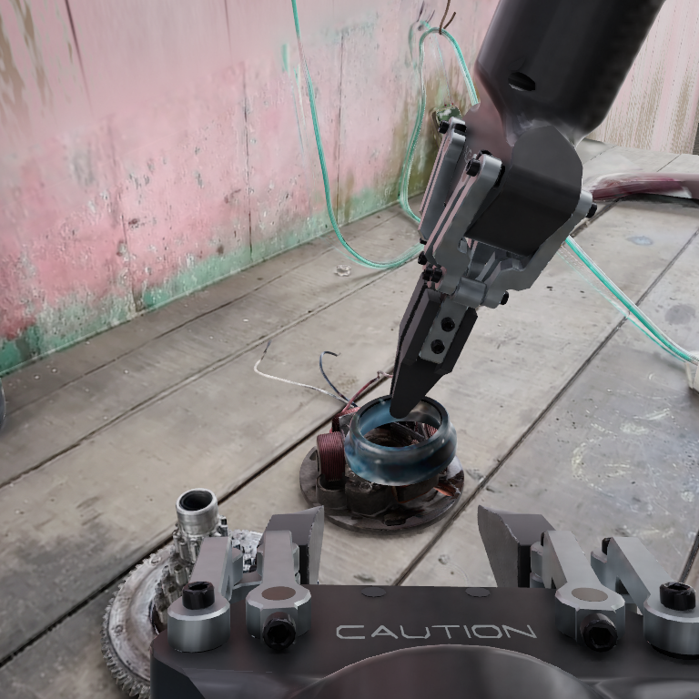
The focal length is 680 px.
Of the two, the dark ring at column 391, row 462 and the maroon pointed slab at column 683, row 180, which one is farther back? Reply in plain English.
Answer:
Farther: the maroon pointed slab
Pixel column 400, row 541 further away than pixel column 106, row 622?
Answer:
Yes.
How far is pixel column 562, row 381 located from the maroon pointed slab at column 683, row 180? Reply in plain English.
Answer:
Roughly 662 mm in a straight line.
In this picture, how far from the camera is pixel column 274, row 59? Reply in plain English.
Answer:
About 794 mm from the camera.
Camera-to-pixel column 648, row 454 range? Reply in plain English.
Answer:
It's about 522 mm away.
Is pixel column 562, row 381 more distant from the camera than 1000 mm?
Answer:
No.
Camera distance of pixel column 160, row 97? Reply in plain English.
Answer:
It's about 683 mm away.
